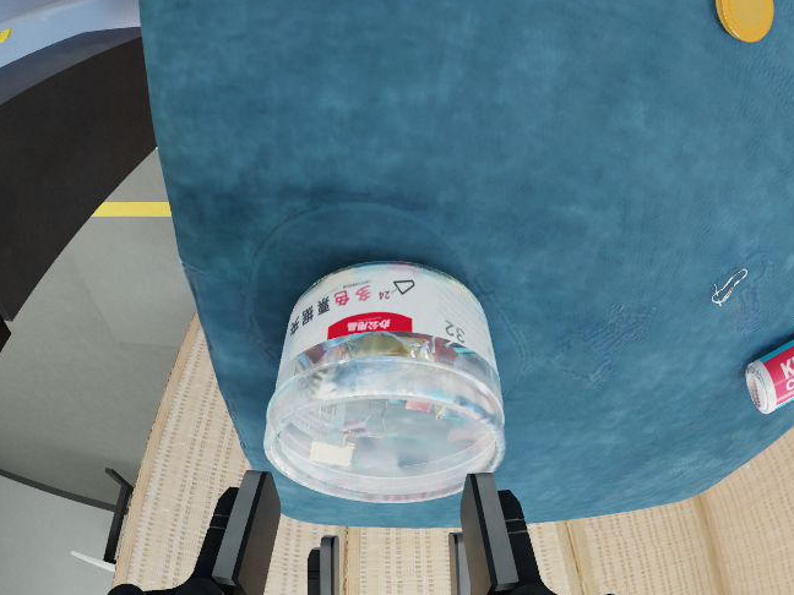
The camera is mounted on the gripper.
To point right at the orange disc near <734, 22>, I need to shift 13.2 cm to the right and 15.6 cm up.
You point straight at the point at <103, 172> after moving 26.0 cm to the left and 7.6 cm up.
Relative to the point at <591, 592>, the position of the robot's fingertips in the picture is higher.
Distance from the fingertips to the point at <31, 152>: 31.2 cm.
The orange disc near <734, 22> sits 8.2 cm from the camera.
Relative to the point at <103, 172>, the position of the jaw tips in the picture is lower.
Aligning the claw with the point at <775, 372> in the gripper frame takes 30.3 cm to the right and 3.8 cm down.
